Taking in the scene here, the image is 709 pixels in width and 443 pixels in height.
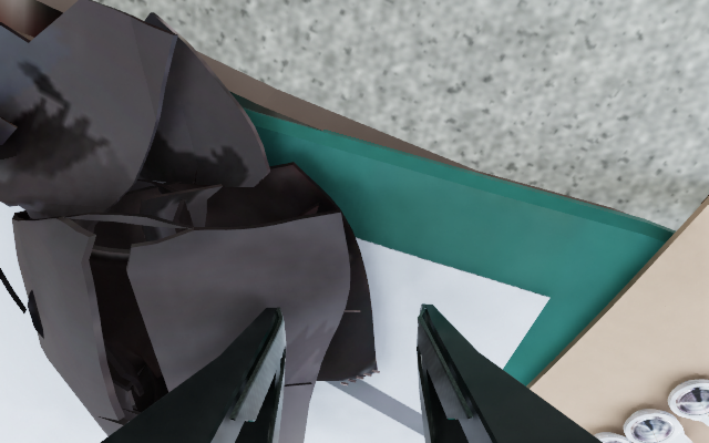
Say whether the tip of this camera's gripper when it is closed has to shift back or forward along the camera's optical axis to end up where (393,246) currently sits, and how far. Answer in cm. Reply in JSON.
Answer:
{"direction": "forward", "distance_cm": 3.8}

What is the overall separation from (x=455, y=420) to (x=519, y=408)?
1.69 inches

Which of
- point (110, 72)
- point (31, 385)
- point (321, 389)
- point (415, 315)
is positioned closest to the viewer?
point (110, 72)

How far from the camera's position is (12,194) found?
0.148 m

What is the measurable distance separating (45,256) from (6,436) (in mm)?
192

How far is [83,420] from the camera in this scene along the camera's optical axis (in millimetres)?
260

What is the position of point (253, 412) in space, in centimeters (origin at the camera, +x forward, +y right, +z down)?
(10.1, -2.0, 3.8)

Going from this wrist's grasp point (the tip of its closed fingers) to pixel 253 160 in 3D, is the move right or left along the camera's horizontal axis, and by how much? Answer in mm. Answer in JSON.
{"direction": "left", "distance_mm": 31}

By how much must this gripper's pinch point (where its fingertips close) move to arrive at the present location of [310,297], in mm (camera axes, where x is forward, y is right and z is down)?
(10, -13, -8)

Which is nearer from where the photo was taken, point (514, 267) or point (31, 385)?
point (514, 267)

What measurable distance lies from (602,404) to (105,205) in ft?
0.675

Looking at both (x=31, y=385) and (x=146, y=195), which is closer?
(x=146, y=195)

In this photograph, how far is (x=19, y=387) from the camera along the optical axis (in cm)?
25.2

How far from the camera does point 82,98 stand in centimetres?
14.7

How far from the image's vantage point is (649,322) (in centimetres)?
18.7

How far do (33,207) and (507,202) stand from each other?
153mm

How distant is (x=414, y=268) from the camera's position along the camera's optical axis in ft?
0.623

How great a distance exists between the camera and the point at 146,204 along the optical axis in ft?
0.507

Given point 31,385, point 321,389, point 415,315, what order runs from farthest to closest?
point 31,385 > point 321,389 > point 415,315

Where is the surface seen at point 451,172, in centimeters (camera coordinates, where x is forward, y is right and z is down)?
(17.3, 3.3, -1.7)

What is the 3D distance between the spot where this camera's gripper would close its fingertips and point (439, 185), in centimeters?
5.8

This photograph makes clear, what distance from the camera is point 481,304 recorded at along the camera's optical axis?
194mm

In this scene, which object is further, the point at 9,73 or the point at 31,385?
the point at 31,385

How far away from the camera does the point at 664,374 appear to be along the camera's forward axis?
199 millimetres

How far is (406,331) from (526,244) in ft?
0.199

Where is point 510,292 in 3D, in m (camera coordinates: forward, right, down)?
(0.190, 0.059, 0.027)

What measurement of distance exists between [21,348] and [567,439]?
248mm
